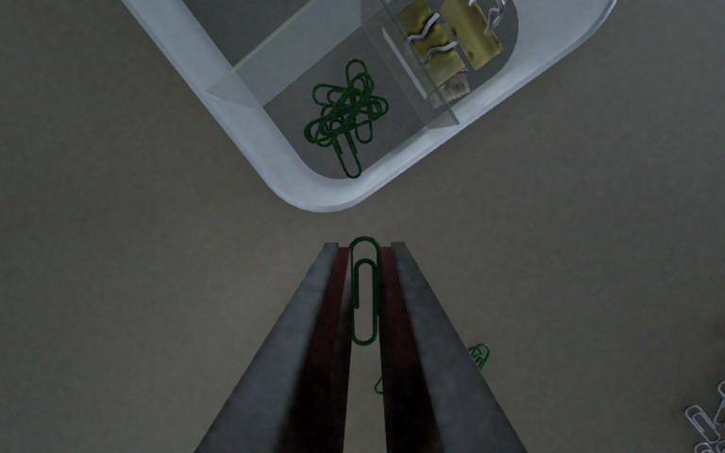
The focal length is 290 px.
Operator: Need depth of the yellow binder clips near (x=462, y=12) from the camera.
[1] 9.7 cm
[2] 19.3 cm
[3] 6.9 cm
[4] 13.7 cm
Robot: [1]
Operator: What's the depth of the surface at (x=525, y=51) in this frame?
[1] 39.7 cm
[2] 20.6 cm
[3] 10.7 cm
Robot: [3]
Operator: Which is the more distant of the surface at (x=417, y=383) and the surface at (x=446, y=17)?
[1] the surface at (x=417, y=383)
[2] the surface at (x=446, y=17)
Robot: [2]
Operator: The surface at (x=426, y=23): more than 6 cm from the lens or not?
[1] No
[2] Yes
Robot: [2]
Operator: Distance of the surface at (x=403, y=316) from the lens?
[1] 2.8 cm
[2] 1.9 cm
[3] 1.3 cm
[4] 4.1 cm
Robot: [4]
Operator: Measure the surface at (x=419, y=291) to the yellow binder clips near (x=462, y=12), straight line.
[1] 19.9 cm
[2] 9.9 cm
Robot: [2]
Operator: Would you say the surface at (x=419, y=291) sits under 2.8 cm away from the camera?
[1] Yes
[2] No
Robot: [2]
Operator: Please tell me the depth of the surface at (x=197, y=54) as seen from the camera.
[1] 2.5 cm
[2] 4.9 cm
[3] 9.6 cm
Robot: [3]
